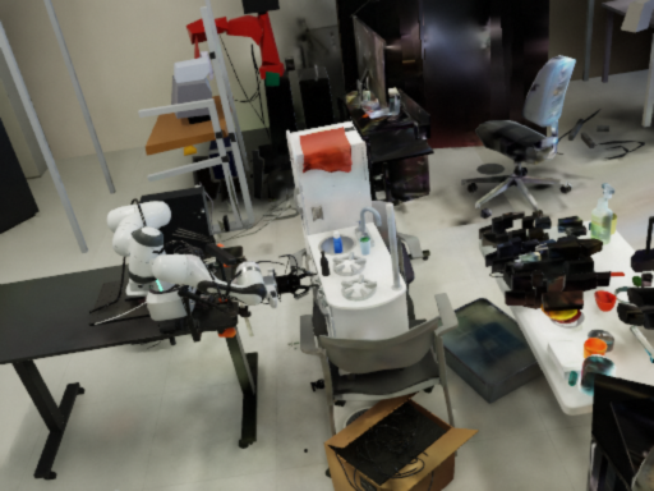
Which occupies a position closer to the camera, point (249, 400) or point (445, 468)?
point (445, 468)

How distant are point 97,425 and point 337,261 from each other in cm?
161.1

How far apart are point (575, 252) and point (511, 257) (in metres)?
0.260

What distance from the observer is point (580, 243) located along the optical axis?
2787 millimetres

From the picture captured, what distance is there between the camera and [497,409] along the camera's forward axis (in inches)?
119.22

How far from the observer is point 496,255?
2895 millimetres

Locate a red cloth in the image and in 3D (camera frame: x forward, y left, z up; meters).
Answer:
(321, 146), at (2.697, 0.024, 0.408)

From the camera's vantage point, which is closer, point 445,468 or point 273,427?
point 445,468

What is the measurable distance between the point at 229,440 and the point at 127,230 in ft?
3.973

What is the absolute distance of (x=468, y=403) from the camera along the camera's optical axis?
10.122ft

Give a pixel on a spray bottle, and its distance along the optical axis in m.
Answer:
(602, 233), 2.934 m

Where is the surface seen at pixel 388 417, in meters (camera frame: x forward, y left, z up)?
(2.662, -0.252, -0.699)

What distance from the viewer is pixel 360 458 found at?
2.530 metres

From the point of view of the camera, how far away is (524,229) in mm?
3057

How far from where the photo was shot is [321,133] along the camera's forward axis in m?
2.818

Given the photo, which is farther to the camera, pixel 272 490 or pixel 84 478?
pixel 84 478

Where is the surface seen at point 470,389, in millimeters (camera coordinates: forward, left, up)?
(3159, -694, -694)

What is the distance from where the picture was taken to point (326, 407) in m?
3.187

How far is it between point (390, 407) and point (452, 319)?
0.433 m
